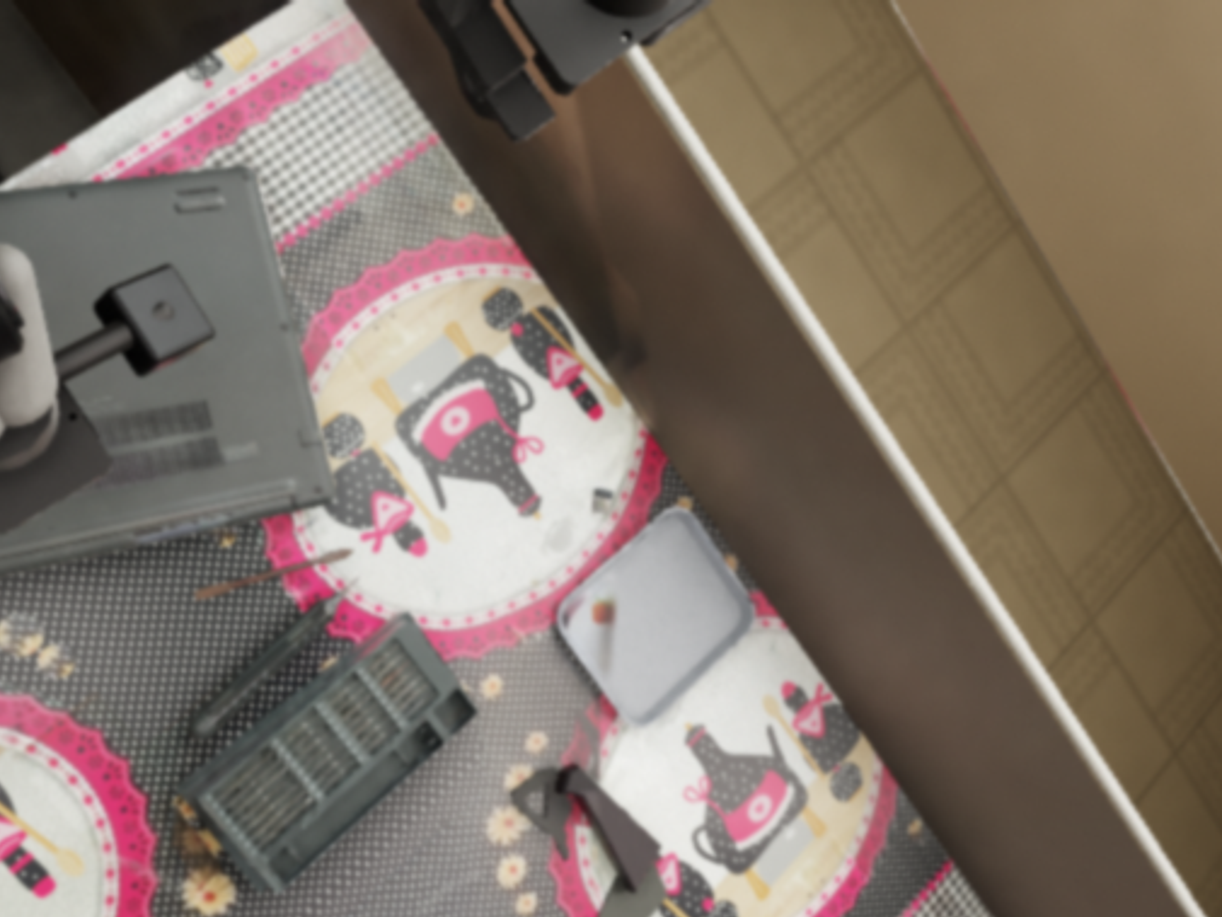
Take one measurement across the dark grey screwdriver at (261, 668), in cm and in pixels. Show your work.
Real span: about 13.8 cm
Edge pixels: (191, 736), (341, 593)
Span in the image = sqrt((341 - 191)^2 + (736 - 593)^2) = 207 px
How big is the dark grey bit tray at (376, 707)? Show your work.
Real span: about 18.1 cm
Edge pixels: (234, 845), (444, 665)
Span in the image = sqrt((444 - 234)^2 + (845 - 665)^2) = 277 px
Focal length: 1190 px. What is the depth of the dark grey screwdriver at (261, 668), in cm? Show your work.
Depth = focal length * real span / span in the image = 1190 * 13.8 / 207 = 79.3 cm
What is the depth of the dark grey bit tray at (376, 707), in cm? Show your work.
Depth = focal length * real span / span in the image = 1190 * 18.1 / 277 = 77.8 cm
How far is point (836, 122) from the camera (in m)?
1.952
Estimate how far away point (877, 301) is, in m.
1.972
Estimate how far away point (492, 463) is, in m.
0.888
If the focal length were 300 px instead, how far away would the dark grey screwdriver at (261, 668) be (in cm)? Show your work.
Depth = focal length * real span / span in the image = 300 * 13.8 / 207 = 20.0 cm
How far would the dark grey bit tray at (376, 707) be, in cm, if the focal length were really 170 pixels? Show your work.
Depth = focal length * real span / span in the image = 170 * 18.1 / 277 = 11.1 cm
